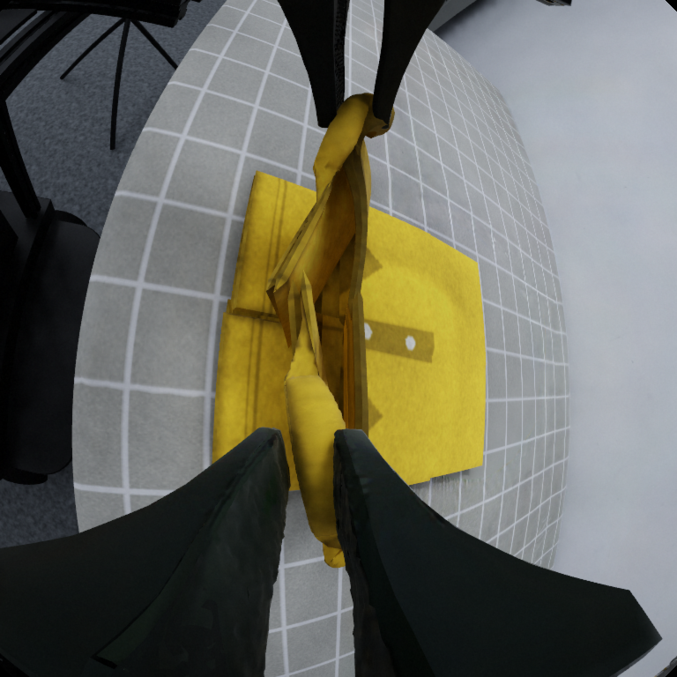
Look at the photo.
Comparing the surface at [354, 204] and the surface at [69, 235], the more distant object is the surface at [69, 235].
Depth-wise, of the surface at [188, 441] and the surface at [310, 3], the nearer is the surface at [310, 3].
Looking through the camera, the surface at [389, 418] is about 169 millimeters away.
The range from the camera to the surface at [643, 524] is 255 millimeters.
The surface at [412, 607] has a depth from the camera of 20 millimeters.
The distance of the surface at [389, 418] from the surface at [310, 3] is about 184 millimeters.
